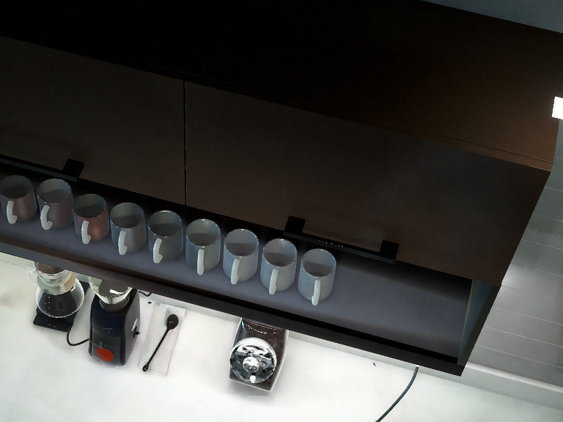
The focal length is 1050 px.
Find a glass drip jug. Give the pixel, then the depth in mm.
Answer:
[53, 302], 3019 mm

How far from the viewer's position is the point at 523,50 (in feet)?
6.384

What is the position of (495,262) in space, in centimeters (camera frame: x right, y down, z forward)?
(41.2, 9.9, 201.8)

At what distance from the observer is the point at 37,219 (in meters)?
2.510

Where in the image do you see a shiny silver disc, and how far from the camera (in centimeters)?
[245, 356], 287.9 centimeters

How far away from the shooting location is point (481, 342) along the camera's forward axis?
2.896 metres

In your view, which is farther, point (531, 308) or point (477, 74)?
point (531, 308)

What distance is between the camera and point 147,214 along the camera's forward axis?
254.0 cm

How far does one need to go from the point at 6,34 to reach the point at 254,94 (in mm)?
463

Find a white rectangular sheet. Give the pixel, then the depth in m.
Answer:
[150, 343], 3.073 m

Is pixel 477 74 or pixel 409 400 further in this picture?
pixel 409 400

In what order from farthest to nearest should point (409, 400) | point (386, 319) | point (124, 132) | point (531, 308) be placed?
point (409, 400)
point (531, 308)
point (386, 319)
point (124, 132)

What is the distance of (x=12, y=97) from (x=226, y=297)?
2.299ft

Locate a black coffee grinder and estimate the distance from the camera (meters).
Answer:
[105,329], 2.893 meters

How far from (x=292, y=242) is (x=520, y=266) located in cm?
56.6

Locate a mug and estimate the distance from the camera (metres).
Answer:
[315,279], 2.351 metres

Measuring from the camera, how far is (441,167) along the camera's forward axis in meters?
1.843

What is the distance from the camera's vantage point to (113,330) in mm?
2889

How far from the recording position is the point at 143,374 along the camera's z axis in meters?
3.013

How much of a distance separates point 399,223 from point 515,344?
3.322 feet

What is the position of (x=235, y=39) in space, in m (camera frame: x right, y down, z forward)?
(-0.084, -0.313, 1.912)

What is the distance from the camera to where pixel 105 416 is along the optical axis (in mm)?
2930
